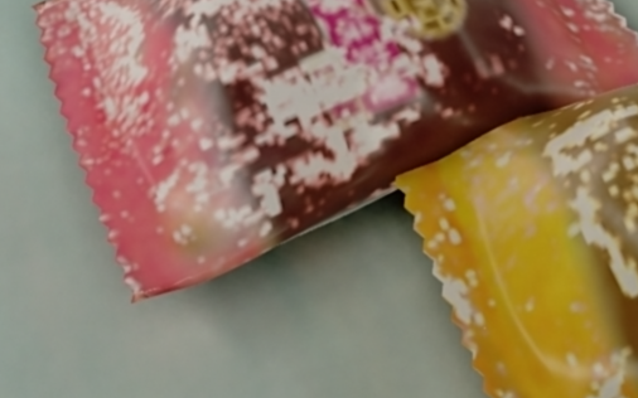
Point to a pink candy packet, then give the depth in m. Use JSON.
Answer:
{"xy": [380, 85], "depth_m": 0.325}

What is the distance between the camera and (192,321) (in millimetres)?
339

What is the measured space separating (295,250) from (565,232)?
4.7cm

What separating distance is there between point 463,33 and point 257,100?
2.7 centimetres

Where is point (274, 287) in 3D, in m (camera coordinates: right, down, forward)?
(-0.006, 0.011, 0.340)

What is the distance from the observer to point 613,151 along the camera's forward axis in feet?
1.013

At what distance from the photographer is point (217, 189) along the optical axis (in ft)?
1.060

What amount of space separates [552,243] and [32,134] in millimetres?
84

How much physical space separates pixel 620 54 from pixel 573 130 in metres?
0.027

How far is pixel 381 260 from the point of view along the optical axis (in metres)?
0.340

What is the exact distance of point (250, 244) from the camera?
322 mm

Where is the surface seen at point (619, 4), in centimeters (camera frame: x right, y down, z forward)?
(4.0, -2.6, 35.5)

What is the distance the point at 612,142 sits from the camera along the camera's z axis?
1.017ft

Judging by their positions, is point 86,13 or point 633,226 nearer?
point 633,226

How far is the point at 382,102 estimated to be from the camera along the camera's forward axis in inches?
12.80

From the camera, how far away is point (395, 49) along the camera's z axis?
1.068 ft
